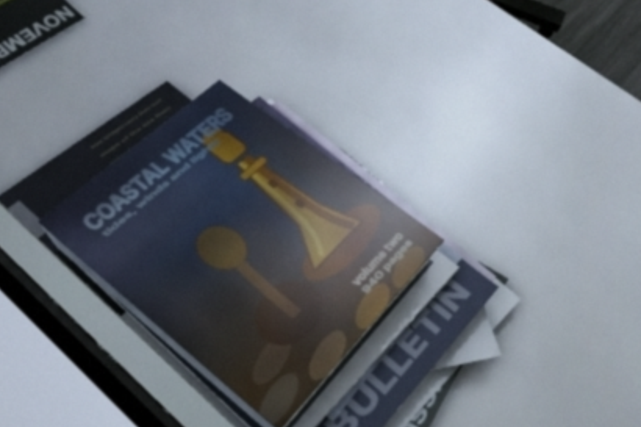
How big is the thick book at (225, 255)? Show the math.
True size ≈ 19.4 cm
Edge pixels: (157, 334), (317, 149)
Apparent size = sqrt((317 - 157)^2 + (334 - 149)^2) = 245 px
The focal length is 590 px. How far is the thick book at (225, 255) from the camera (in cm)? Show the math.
Depth = focal length * true size / apparent size = 590 * 19.4 / 245 = 46.7 cm
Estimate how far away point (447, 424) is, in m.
0.482
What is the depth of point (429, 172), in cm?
58.9
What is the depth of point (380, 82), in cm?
63.4
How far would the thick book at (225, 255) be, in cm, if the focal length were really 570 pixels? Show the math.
Depth = focal length * true size / apparent size = 570 * 19.4 / 245 = 45.1 cm
